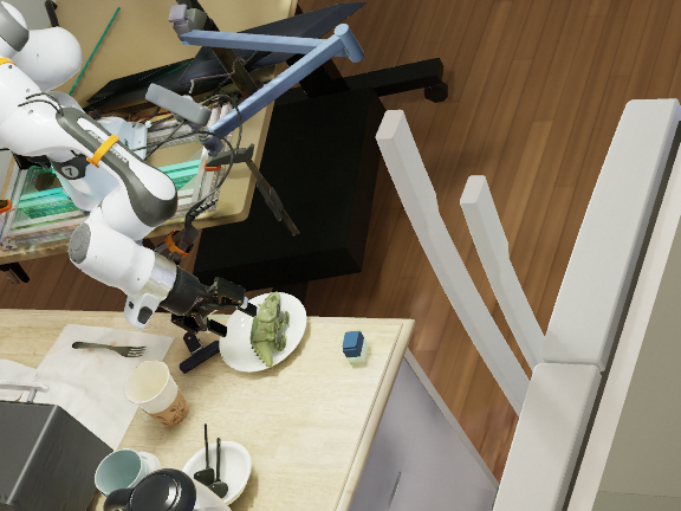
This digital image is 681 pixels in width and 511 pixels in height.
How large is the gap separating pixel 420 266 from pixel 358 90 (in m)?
0.461

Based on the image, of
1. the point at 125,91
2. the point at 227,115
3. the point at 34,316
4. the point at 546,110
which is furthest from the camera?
the point at 546,110

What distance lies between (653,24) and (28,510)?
91.64 inches

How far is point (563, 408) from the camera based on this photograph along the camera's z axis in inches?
90.24

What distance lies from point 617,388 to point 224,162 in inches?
75.13

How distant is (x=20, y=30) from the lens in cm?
362.6

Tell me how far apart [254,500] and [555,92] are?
193.9 centimetres

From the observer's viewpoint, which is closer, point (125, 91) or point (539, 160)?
point (125, 91)

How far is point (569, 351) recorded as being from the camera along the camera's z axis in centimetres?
233.9

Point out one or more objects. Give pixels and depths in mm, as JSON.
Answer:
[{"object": "white bowl", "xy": [234, 466], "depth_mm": 3596}, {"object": "green toy", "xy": [267, 337], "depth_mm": 3699}, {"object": "fork", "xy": [83, 345], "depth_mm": 3942}, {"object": "paper cup", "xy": [157, 382], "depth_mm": 3729}]

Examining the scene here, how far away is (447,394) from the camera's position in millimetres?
4708

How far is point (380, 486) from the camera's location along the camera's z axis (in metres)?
3.611

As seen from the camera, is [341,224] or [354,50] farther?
[341,224]

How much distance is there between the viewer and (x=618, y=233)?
7.931ft

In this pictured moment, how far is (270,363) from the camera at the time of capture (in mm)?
3679

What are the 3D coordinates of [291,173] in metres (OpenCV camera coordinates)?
(-0.117, -0.196, 4.998)

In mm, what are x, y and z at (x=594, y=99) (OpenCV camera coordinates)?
(619, -379, 5095)

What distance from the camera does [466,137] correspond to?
5.197 meters
